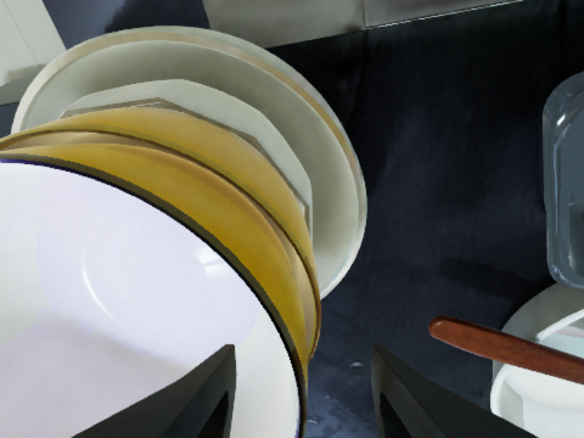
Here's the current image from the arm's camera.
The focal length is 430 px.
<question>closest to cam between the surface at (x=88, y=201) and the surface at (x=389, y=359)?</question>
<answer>the surface at (x=389, y=359)</answer>
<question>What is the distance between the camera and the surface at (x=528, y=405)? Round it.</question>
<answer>34 centimeters</answer>
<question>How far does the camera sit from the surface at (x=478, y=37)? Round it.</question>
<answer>20 centimeters</answer>
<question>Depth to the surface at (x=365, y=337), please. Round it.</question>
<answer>33 centimeters</answer>
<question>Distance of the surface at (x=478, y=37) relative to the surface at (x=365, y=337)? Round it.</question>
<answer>22 centimeters</answer>
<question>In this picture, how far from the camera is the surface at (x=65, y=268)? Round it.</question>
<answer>18 centimeters</answer>
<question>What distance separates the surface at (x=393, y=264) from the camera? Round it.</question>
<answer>28 centimeters</answer>
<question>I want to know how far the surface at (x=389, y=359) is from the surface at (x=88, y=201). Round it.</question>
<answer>13 centimeters</answer>
